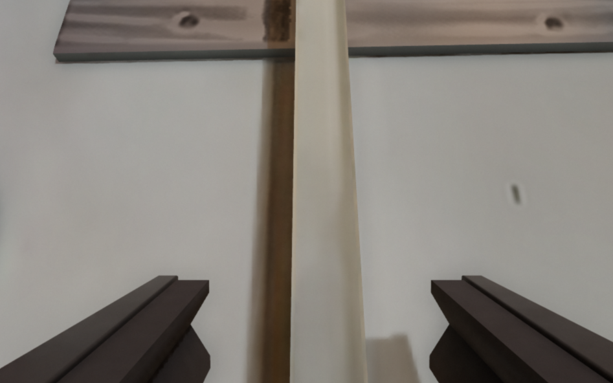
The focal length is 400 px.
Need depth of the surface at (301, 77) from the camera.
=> Looks like 10.7 centimetres.
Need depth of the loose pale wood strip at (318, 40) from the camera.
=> Looks like 11.4 centimetres.
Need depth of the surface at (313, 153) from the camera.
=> Looks like 9.7 centimetres.
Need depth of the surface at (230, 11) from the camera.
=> Looks like 17.6 centimetres.
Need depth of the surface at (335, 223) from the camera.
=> Looks like 9.0 centimetres.
